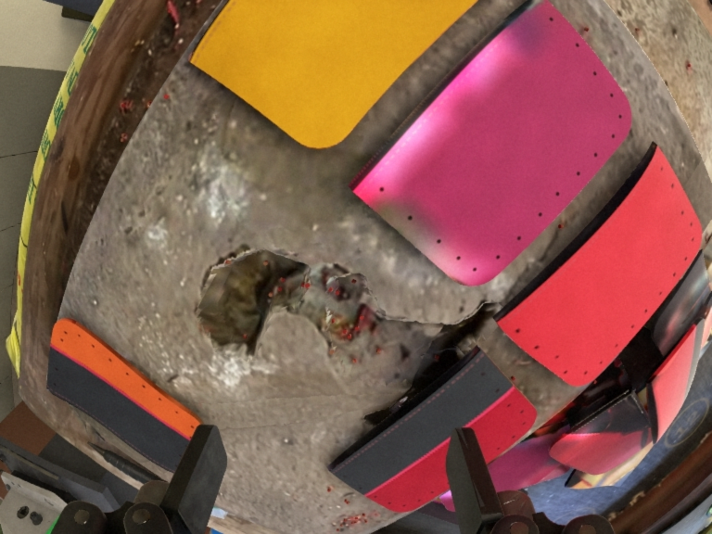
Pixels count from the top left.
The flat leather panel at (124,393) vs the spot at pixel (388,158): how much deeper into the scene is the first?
It's 4.9 centimetres farther away.

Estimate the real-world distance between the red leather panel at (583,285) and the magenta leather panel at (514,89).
I get 8.7 centimetres.

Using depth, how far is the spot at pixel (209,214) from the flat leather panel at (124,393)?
roughly 12.6 centimetres

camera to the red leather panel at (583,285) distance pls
13.5 centimetres or so.

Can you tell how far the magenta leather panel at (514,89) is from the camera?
11.2 centimetres, roughly.

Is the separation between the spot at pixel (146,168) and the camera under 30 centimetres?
yes

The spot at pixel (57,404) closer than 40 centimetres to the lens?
yes

